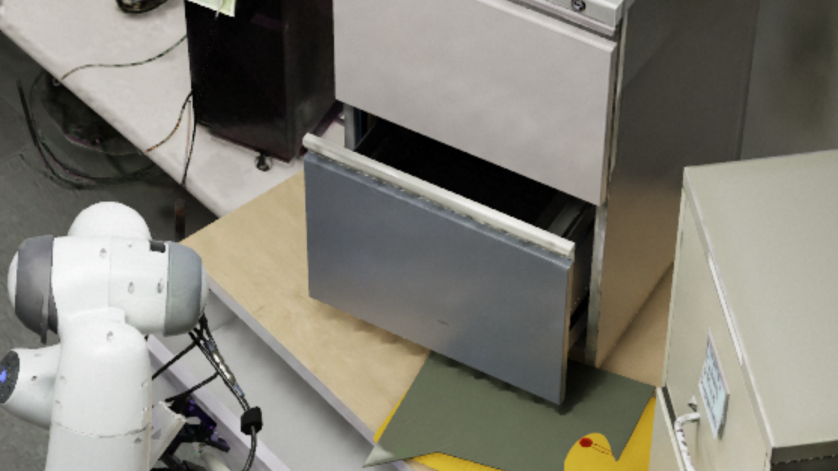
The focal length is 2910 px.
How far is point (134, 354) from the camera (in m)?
3.139
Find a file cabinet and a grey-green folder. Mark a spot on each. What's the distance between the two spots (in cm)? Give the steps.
File cabinet: pixel (503, 30), depth ≈ 345.4 cm
Grey-green folder: pixel (480, 408), depth ≈ 380.3 cm
Difference across the image ≈ 45.7 cm
Depth difference = 380.3 - 345.4 = 34.9 cm
Distance = √(difference across the image² + depth difference²) = √(45.7² + 34.9²) = 57.5 cm
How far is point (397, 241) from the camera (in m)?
3.702
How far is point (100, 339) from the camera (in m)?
3.131
